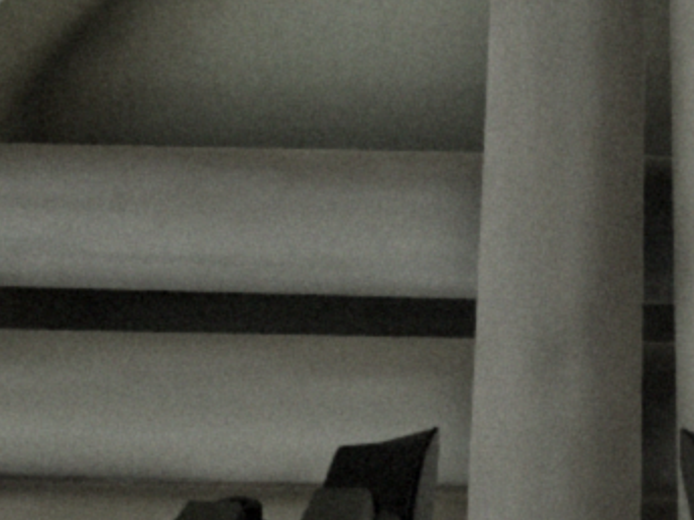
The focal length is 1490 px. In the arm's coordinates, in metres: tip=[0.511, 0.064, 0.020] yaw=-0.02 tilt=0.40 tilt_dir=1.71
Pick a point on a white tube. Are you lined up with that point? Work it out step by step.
White tube: pixel (176, 198)
Going straight down, the gripper lands at: (562, 453)
Error right in the picture ≈ -0.077 m
Error up in the picture ≈ 0.051 m
Picture right, in the arm's axes = (cos(yaw), sin(yaw)) = (cos(-0.02), sin(-0.02)) = (1.000, -0.020)
Picture up, in the arm's axes = (-sin(yaw), cos(yaw)) = (0.020, 1.000)
Move = error right × picture right + error up × picture up = -0.077 × (1.000, -0.020) + 0.051 × (0.020, 1.000) = (-0.076, 0.053) m
Goal = tip + move = (0.511, 0.064) + (-0.076, 0.053) = (0.435, 0.117) m
Length of the move = √((-0.076)² + 0.053²) = 0.093 m
Lined up (within 0.02 m)? 0.093 ≥ 0.02, so no
